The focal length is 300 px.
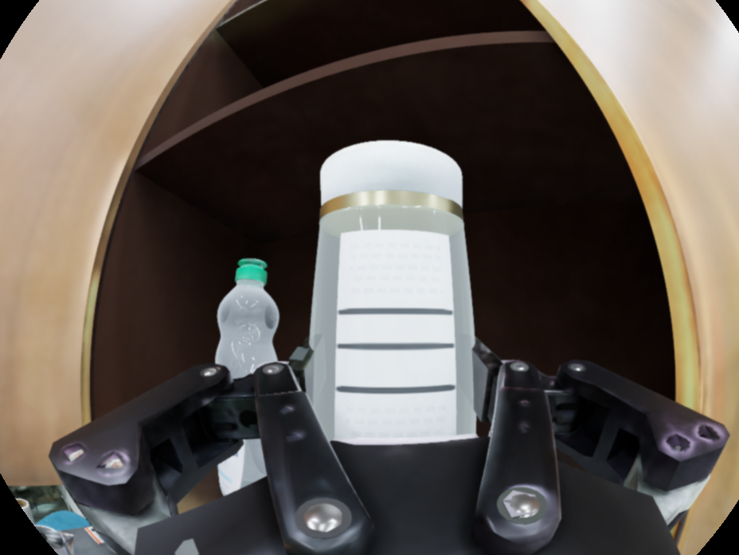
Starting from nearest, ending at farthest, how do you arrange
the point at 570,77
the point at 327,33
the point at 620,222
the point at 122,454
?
the point at 122,454 < the point at 570,77 < the point at 620,222 < the point at 327,33

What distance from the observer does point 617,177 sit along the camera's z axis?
0.277m

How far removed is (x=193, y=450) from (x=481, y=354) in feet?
0.325

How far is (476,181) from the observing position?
32.5cm

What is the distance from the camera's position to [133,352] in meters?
0.261

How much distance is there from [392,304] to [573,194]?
380mm

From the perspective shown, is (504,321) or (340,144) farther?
(504,321)

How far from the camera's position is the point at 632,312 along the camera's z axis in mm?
292

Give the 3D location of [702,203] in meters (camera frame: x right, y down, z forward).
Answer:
(0.151, -0.031, 0.069)

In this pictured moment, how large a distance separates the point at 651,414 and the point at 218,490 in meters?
0.323

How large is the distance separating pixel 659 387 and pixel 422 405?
1.413 feet

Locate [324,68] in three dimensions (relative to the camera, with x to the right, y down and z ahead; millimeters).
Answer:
(-37, -164, 192)

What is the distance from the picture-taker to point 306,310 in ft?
1.475

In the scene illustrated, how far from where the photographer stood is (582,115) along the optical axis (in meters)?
0.197

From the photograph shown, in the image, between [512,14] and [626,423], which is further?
[512,14]

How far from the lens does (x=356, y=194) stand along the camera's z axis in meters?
0.114

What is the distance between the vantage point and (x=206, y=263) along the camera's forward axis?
39.4 centimetres

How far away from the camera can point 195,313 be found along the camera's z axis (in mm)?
365

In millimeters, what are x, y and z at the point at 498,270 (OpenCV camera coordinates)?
(173, -8, 373)

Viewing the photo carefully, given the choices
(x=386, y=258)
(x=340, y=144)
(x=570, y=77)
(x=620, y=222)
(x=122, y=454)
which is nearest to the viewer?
(x=122, y=454)

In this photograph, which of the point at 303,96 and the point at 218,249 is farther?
the point at 218,249

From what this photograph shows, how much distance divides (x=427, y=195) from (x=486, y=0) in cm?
51.3

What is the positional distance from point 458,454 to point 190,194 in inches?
16.34
